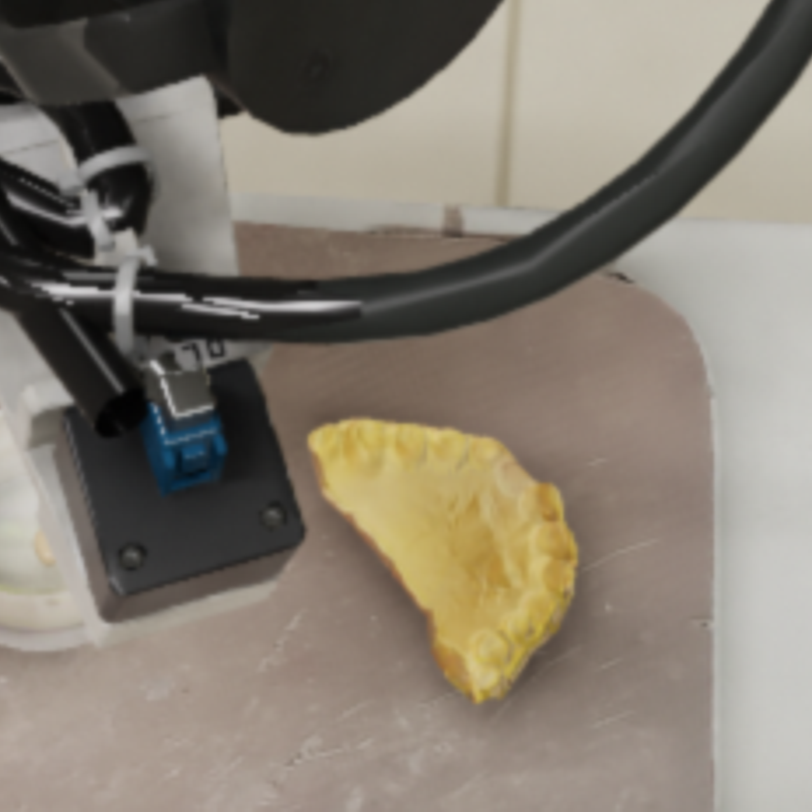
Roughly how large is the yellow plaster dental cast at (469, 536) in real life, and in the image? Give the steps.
Real size: about 5.4 cm
Opposite edges: (393, 424), (542, 642)
Apparent size = sqrt((542 - 393)^2 + (642 - 424)^2) = 264 px
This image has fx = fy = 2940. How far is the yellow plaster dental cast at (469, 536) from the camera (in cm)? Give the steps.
Depth = focal length * real size / apparent size = 2940 * 5.4 / 264 = 60.1 cm
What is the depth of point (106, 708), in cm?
57.6
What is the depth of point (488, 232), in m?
0.663
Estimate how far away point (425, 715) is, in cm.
58.2
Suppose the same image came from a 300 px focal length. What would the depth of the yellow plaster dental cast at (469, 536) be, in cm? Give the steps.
Depth = focal length * real size / apparent size = 300 * 5.4 / 264 = 6.1 cm
